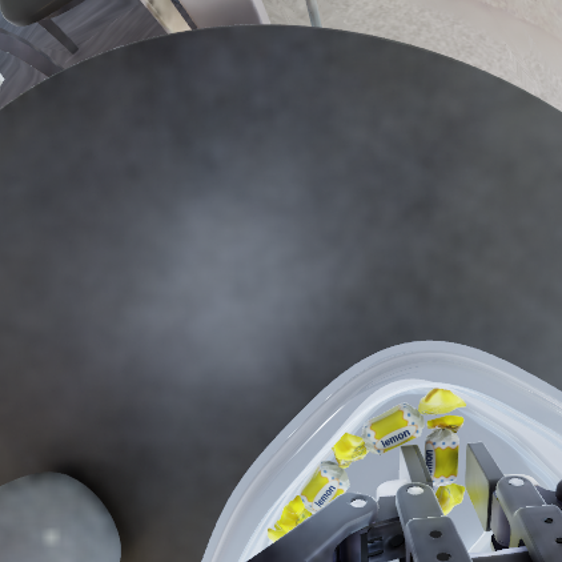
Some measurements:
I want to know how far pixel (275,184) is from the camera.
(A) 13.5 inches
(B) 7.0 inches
(B)
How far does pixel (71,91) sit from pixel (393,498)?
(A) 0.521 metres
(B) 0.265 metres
(B)
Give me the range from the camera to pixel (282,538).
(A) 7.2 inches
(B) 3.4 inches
(B)
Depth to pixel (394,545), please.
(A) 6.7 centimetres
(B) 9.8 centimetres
(B)
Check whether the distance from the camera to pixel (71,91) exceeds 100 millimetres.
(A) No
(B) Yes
(B)
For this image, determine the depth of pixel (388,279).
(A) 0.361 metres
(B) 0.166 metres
(B)
